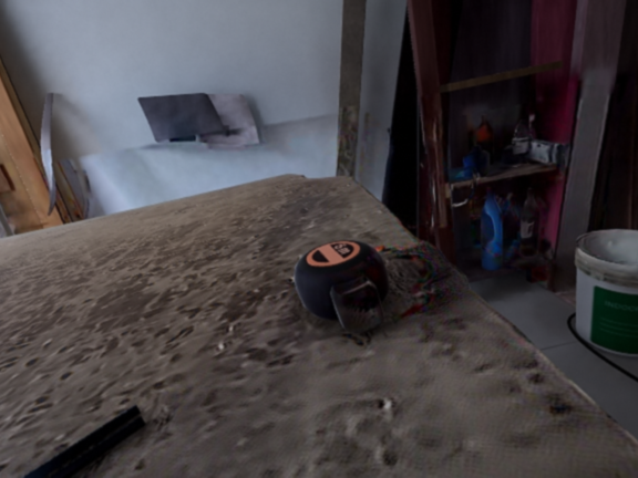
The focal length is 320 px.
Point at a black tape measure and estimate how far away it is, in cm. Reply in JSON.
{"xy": [333, 270], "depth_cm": 21.0}
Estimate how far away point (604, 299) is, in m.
1.111
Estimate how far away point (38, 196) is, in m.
1.352
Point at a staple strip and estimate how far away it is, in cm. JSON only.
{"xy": [68, 456], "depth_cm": 16.3}
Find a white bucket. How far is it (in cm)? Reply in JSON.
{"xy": [611, 272], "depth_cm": 106.0}
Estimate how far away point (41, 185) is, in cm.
134.2
